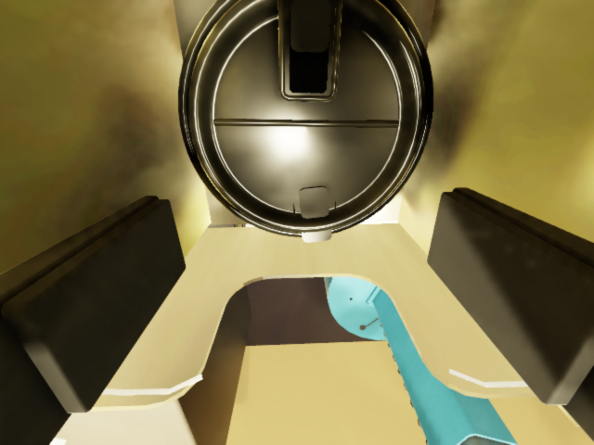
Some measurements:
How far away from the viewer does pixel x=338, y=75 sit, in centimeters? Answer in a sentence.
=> In camera coordinates, pixel x=338, y=75 has a depth of 8.1 centimeters.
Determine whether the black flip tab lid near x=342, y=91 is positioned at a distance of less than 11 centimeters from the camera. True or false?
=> True
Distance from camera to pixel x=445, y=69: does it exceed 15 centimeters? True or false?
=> False
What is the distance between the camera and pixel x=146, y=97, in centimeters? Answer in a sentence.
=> Along the camera's viewing axis, pixel x=146, y=97 is 7.9 centimeters out.
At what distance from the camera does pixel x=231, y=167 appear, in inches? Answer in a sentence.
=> Pixel x=231, y=167 appears at a camera distance of 3.7 inches.
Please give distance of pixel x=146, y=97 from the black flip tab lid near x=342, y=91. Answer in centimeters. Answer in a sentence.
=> Pixel x=146, y=97 and the black flip tab lid near x=342, y=91 are 6.1 centimeters apart.
